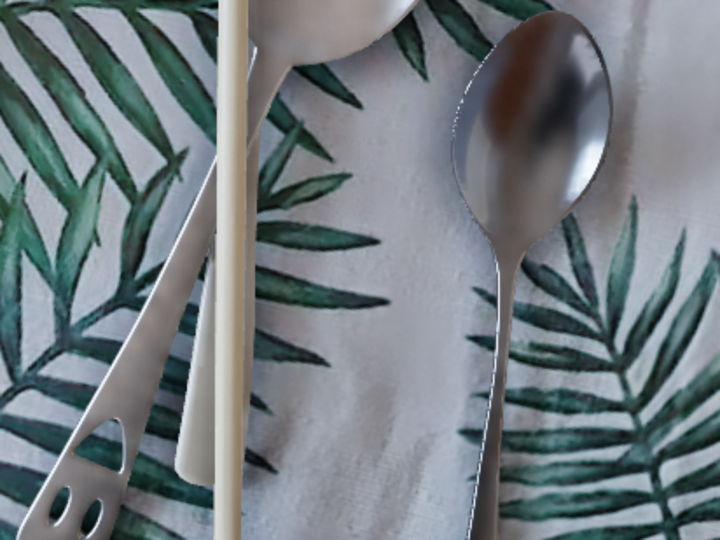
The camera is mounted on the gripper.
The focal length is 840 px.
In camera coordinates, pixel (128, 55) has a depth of 7 inches.
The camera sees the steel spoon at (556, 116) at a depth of 7 inches.
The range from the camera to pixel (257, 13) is 7 inches.
